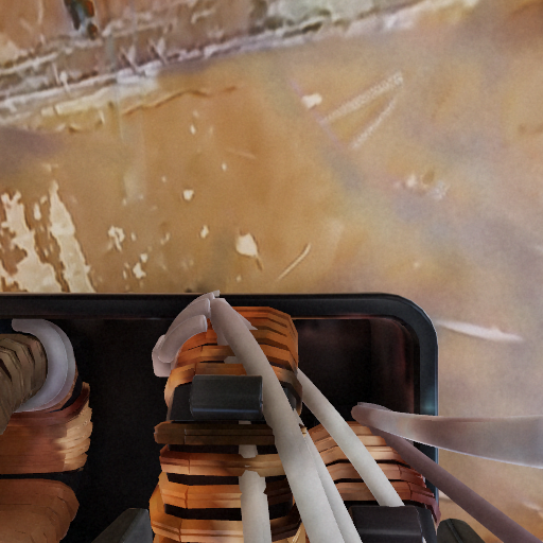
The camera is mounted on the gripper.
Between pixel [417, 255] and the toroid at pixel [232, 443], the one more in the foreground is the toroid at pixel [232, 443].
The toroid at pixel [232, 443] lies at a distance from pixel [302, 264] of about 13.2 centimetres.
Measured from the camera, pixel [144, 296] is 16.4 centimetres away.
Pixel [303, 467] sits 10.4 centimetres from the camera.
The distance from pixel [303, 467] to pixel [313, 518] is 1.2 centimetres.
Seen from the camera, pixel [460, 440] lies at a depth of 7.1 centimetres.
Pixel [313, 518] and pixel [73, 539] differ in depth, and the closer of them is pixel [313, 518].
